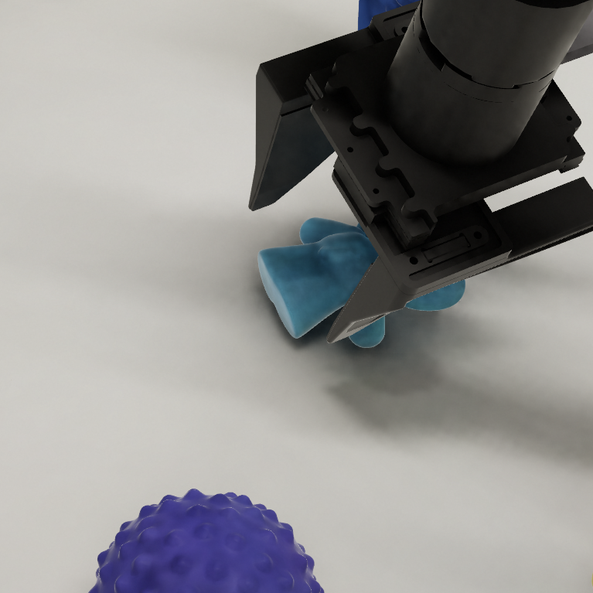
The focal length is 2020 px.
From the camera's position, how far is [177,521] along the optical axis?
2.366 ft

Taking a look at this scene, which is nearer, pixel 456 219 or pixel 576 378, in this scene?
pixel 456 219

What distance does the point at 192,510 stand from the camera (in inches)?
28.46

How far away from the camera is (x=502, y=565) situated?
0.81 m

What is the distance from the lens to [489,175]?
77.8cm

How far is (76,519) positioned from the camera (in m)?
0.82

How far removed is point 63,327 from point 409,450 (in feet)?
0.54

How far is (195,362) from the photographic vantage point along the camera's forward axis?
880 millimetres

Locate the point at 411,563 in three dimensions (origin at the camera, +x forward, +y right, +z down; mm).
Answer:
(809, 46, 106)

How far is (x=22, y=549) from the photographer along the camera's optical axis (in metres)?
0.81

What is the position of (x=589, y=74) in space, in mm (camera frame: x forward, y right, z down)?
(1018, 147, -112)

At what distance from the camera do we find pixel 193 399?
86.5 centimetres

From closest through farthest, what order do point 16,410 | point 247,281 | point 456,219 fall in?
point 456,219
point 16,410
point 247,281

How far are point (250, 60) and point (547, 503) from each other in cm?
30.5

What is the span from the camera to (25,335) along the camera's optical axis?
0.89 m

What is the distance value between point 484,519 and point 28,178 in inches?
11.18

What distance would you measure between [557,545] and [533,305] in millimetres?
132

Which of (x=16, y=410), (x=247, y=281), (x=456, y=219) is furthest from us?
(x=247, y=281)

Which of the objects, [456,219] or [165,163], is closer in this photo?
[456,219]

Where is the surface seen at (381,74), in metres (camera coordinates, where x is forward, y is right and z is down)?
(0.790, 0.033, -0.087)

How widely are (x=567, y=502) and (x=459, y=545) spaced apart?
1.98 inches

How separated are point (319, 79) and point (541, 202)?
0.10m

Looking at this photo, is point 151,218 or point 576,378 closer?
point 576,378
